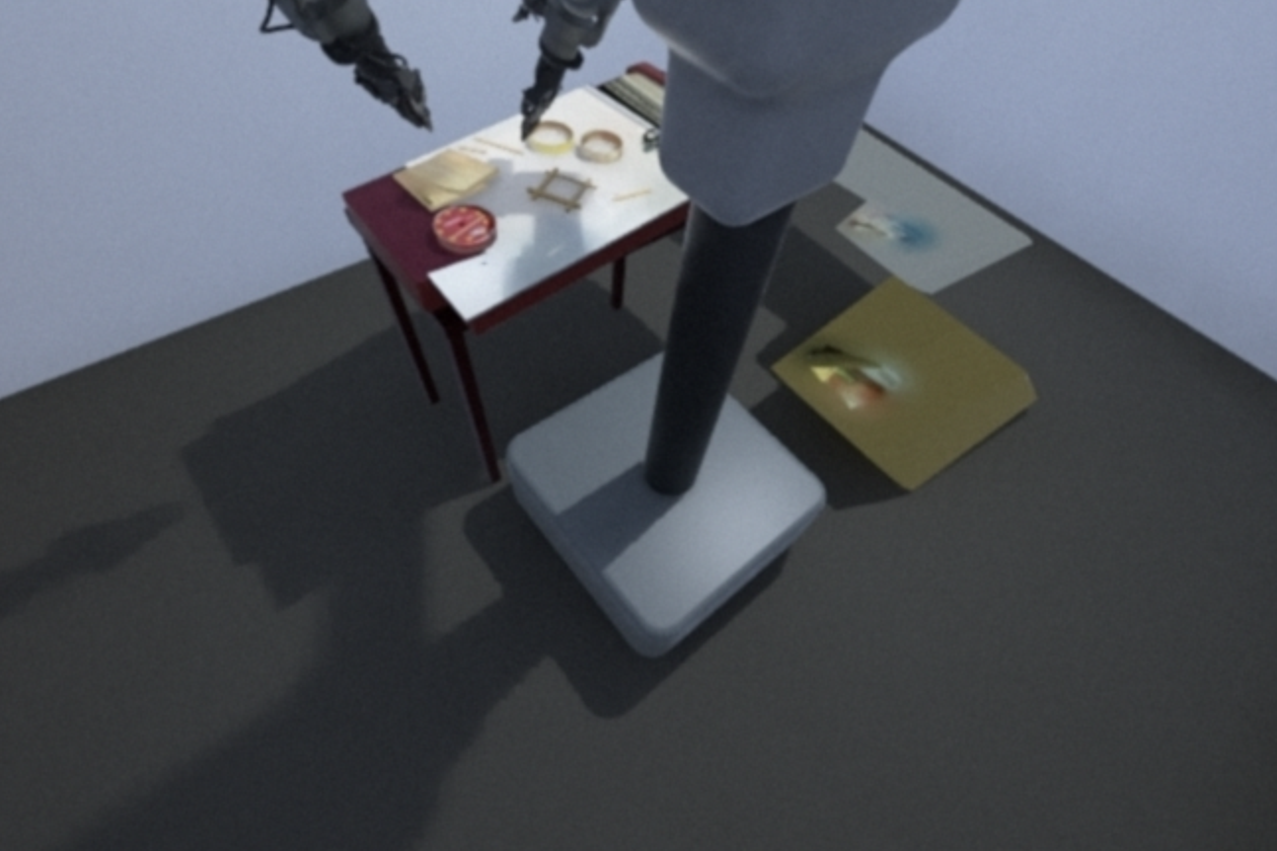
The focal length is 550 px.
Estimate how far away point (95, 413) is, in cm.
151.0
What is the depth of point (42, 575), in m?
1.284
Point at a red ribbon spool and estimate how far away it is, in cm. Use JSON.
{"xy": [452, 232], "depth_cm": 96.8}
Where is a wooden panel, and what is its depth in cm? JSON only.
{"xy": [456, 180], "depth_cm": 105.2}
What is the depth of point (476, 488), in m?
1.511
